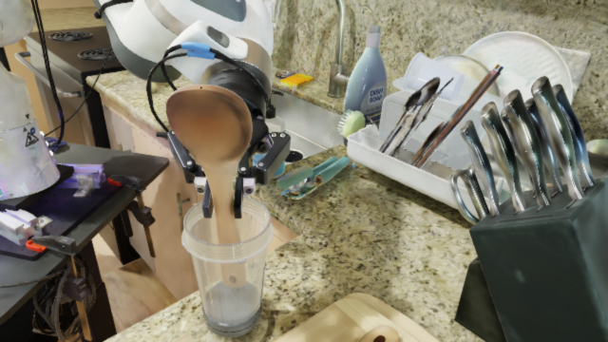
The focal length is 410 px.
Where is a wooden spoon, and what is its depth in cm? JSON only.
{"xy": [190, 110], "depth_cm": 32.6}
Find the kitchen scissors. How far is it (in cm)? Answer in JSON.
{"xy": [479, 198], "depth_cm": 53.9}
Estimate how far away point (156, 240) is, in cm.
150.1
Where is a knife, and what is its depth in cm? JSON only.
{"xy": [479, 157], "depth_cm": 48.7}
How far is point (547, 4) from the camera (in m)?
0.878
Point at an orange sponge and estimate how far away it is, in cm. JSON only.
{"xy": [295, 84], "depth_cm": 138.4}
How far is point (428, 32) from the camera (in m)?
1.097
